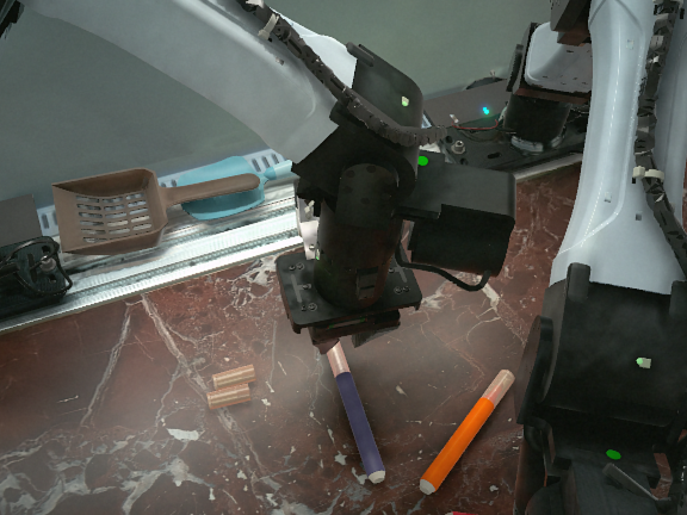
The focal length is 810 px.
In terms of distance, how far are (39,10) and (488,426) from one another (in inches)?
18.97

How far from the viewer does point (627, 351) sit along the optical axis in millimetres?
407

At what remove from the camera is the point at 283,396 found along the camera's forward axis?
0.701 meters

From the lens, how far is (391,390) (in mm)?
710

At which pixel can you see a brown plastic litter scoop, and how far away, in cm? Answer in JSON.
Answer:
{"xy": [118, 184], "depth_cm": 81.1}

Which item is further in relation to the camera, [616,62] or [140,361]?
[140,361]

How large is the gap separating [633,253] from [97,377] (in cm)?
47.6

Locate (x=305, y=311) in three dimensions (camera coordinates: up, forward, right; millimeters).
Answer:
(-40, 601, -28)

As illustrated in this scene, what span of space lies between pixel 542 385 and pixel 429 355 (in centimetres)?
30.4

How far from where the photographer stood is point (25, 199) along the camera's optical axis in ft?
2.630

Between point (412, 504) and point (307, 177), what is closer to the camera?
point (307, 177)

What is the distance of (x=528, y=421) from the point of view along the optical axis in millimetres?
435

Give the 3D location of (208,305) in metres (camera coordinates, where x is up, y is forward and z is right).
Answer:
(-0.045, 0.752, -0.126)

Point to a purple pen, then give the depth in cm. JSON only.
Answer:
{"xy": [344, 382], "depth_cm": 69.6}

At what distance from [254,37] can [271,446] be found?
0.366 m

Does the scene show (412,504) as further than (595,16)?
Yes

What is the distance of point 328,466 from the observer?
665mm

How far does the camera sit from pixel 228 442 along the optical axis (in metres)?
0.673

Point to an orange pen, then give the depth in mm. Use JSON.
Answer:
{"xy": [484, 404], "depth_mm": 690}

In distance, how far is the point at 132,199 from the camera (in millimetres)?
817
